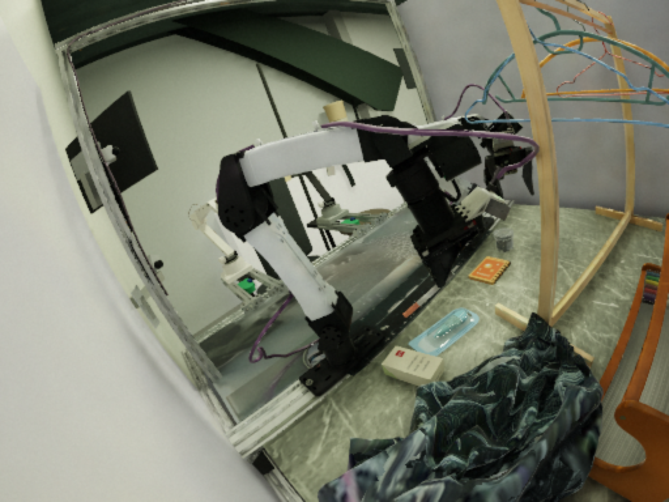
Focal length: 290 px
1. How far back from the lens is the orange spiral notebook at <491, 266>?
684 mm
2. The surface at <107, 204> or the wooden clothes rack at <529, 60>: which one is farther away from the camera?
the surface at <107, 204>
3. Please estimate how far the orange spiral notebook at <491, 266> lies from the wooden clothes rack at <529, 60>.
542 mm
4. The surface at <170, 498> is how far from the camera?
139 mm
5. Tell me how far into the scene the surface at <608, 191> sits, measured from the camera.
658 mm
